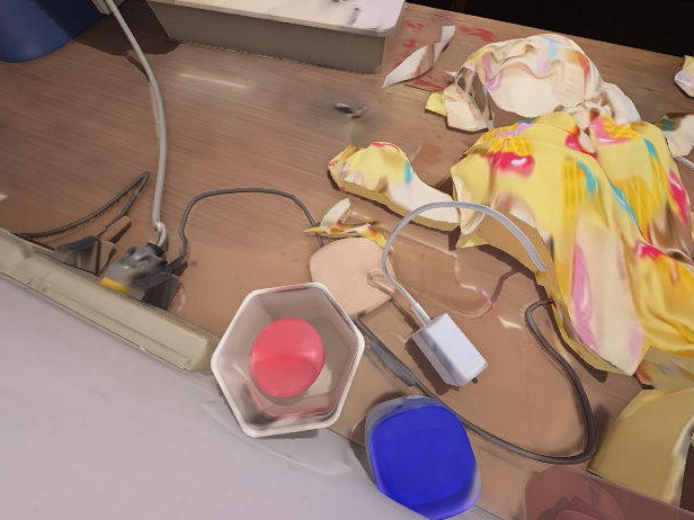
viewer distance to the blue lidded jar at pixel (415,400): 176 millimeters
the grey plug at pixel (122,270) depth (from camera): 225 millimeters
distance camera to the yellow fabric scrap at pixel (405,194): 265 millimeters
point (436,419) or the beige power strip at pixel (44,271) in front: point (436,419)
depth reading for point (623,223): 220 millimeters
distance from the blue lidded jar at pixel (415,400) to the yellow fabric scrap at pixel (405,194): 188 millimeters
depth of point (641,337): 196 millimeters
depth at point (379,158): 269 millimeters
